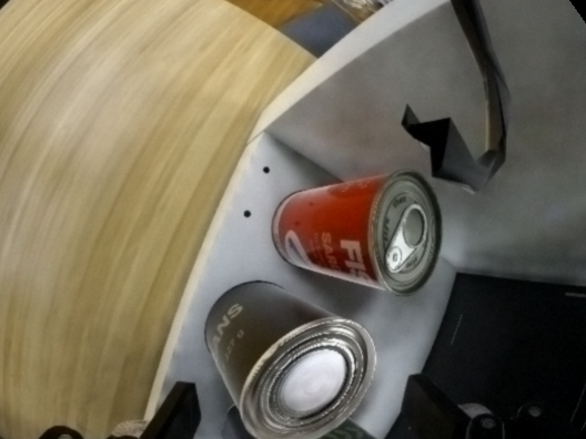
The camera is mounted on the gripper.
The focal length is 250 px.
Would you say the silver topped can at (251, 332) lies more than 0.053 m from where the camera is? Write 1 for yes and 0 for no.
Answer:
1
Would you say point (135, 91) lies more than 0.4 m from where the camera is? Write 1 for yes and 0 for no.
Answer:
0
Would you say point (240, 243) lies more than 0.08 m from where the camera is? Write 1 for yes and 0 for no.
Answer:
1
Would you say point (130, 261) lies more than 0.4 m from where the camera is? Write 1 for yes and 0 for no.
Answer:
0
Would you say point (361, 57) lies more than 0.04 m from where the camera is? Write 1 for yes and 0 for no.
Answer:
1
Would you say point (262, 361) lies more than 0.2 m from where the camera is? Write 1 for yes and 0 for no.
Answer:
0
